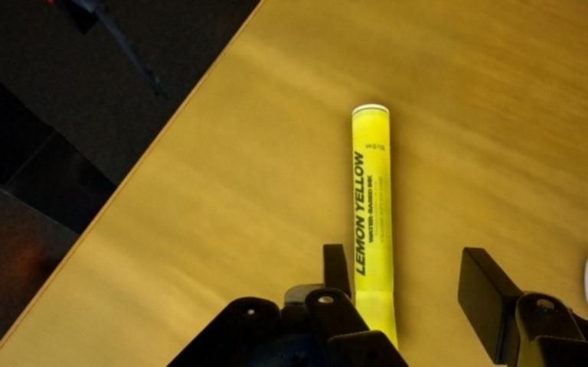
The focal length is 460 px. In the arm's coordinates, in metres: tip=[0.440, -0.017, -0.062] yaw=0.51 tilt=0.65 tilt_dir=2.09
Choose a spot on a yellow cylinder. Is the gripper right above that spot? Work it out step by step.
Yellow cylinder: at (374, 227)
Going straight down, the gripper lands at: (385, 283)
Offset right in the picture ~ -0.005 m
Offset up in the picture ~ 0.024 m
Picture right, in the arm's axes = (cos(yaw), sin(yaw)) = (cos(0.51), sin(0.51)) = (0.873, 0.488)
Picture up, in the arm's axes = (-sin(yaw), cos(yaw)) = (-0.488, 0.873)
Move = offset right * picture right + offset up * picture up = -0.005 * (0.873, 0.488) + 0.024 * (-0.488, 0.873) = (-0.016, 0.019) m
Target = tip + move = (0.440, -0.017) + (-0.016, 0.019) = (0.424, 0.002) m
Length of the move = sqrt((-0.016)**2 + 0.019**2) = 0.025 m
Lined up (within 0.02 m)? 0.025 >= 0.02, so no
